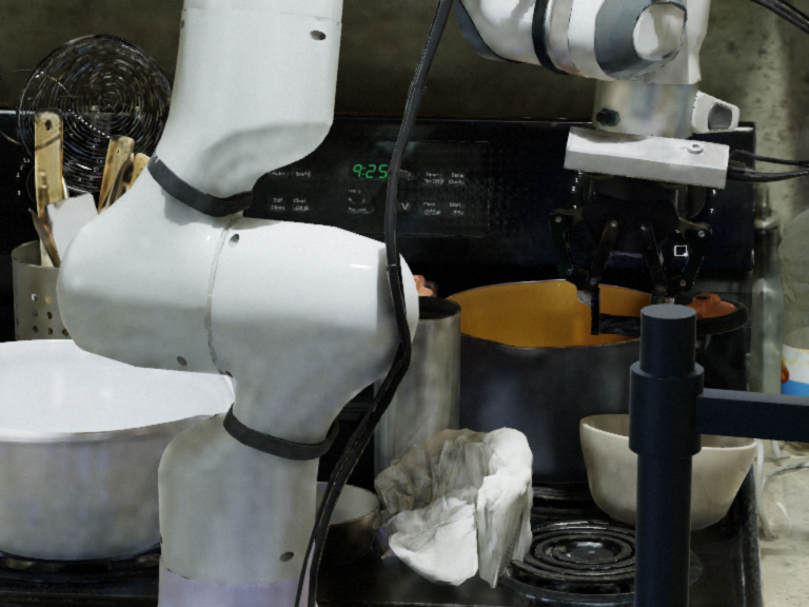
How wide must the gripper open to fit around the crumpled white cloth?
approximately 0.13 m
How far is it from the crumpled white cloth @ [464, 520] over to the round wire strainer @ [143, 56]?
approximately 0.59 m
